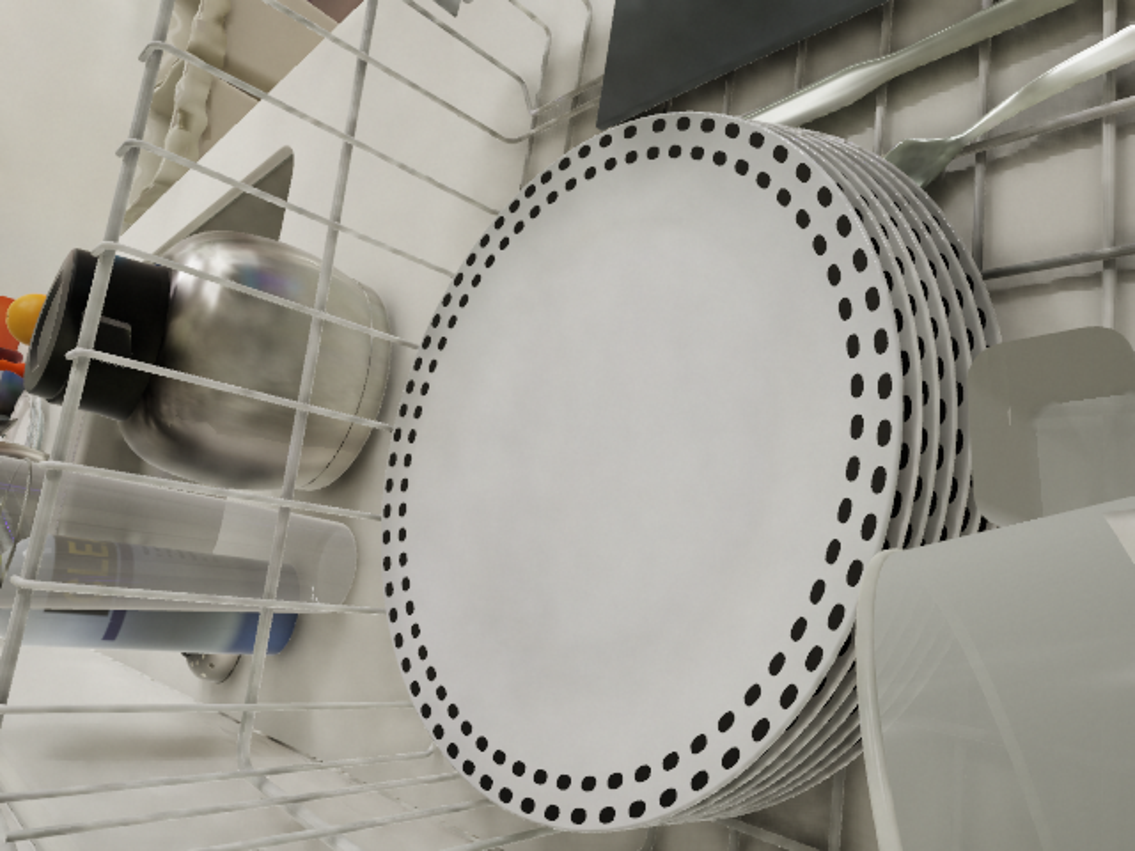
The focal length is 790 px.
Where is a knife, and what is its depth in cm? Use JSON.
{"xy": [825, 96], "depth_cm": 29.7}
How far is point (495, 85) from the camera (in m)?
0.501
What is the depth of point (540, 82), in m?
0.457
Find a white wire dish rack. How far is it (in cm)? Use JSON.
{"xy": [309, 369], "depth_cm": 38.7}
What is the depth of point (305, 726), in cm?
49.2
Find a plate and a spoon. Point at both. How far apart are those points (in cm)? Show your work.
Plate: pixel (550, 646), depth ≈ 29.5 cm
Spoon: pixel (1105, 55), depth ≈ 22.6 cm
Offset across the image ≈ 24.7 cm
Depth offset = 29.5 - 22.6 = 6.9 cm
Total distance = sqrt(offset across the image^2 + depth offset^2) = sqrt(24.7^2 + 6.9^2) = 25.6 cm
